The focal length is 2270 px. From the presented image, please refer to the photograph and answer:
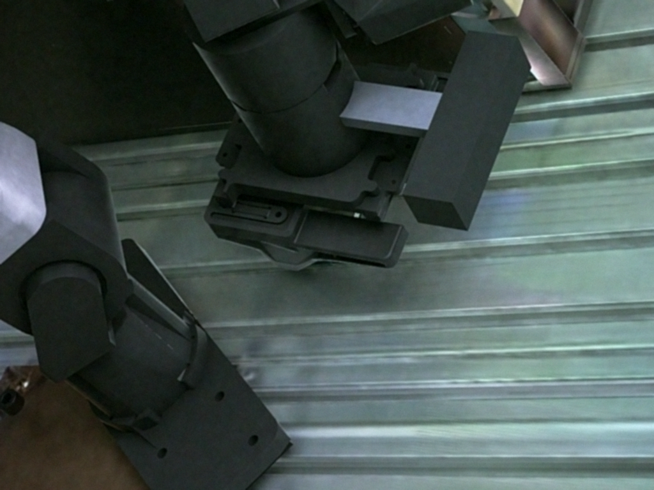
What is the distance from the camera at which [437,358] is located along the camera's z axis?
42.71 inches

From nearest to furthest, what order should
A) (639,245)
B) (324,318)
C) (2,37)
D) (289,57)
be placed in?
(289,57)
(639,245)
(324,318)
(2,37)

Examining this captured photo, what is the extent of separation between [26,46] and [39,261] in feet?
0.816

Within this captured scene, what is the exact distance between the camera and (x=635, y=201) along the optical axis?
1068 millimetres

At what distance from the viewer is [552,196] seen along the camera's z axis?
3.610ft

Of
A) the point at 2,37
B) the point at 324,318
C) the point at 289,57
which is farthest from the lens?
the point at 2,37

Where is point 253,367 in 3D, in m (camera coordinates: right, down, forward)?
(-0.037, 0.062, 1.154)

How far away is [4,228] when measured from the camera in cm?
102.9

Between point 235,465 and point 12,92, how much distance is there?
1.080 ft

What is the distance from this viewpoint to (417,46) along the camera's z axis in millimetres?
1144

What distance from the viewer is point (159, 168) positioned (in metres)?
1.289

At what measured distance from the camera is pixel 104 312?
106.6 centimetres

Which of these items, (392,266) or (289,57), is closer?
(289,57)

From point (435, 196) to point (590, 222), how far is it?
0.106 m

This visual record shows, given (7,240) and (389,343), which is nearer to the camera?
(7,240)

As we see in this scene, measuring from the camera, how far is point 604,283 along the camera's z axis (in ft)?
3.446

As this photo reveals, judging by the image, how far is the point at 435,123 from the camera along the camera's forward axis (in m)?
1.025

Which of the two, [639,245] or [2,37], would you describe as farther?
[2,37]

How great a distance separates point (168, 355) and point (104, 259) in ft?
0.289

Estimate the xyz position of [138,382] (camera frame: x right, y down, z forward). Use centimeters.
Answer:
(-9.3, 6.8, 111.9)

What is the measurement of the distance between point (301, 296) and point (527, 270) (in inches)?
5.36

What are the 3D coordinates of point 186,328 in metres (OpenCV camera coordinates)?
(-0.071, 0.042, 1.143)

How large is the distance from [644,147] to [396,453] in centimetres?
18.8
